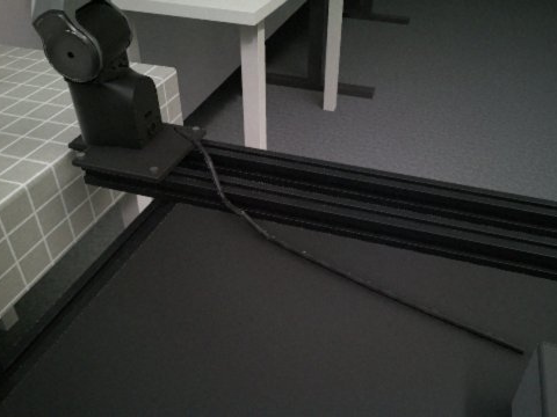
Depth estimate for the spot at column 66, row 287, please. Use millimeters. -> 1510 mm
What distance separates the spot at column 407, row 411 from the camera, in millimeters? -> 386 mm
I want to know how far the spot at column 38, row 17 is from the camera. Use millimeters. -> 551 mm
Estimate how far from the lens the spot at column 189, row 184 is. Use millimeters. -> 592 mm
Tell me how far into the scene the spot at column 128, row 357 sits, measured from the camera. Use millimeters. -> 430 mm
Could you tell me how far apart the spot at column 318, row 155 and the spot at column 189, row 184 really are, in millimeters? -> 1553 mm
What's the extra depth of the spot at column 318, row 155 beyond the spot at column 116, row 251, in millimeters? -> 1562 mm
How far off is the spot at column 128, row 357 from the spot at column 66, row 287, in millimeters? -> 1184 mm
